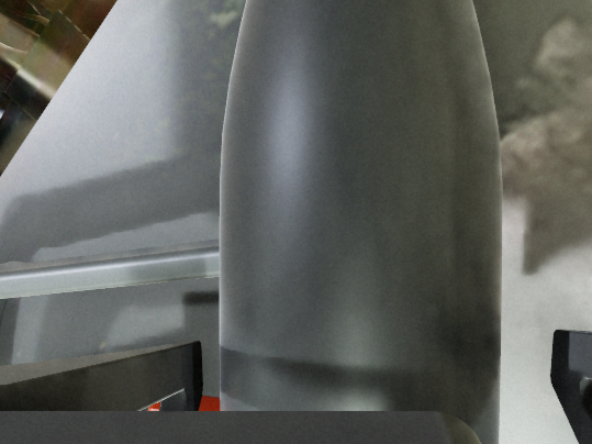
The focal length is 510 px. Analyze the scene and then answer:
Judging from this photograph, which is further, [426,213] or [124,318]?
[124,318]

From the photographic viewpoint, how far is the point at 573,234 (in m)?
0.148

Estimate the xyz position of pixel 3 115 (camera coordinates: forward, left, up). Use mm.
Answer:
(557, 309, 113)

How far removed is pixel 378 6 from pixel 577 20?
0.081 metres

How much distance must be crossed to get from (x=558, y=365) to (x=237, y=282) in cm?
8.1

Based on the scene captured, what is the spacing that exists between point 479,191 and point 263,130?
0.045m

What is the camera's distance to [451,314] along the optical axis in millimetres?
99

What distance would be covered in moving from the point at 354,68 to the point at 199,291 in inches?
4.34

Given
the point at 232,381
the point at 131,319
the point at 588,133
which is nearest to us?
the point at 232,381

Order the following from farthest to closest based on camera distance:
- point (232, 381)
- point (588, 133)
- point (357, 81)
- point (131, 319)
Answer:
point (131, 319)
point (588, 133)
point (232, 381)
point (357, 81)

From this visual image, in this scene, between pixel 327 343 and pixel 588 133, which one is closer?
pixel 327 343

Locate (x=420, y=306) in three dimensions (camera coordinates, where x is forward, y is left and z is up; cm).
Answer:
(9.6, -2.4, -1.6)

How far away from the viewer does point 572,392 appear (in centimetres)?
11.7

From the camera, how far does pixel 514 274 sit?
15.4cm

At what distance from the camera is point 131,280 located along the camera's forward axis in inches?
5.54

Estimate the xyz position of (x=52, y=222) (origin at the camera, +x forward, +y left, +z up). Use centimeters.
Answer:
(18.8, 8.6, 0.0)

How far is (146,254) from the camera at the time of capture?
141mm

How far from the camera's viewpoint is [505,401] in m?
0.161

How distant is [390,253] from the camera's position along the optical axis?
0.094m

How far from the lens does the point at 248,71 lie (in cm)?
10.4

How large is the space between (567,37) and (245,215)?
108 millimetres

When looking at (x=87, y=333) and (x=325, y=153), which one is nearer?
(x=325, y=153)
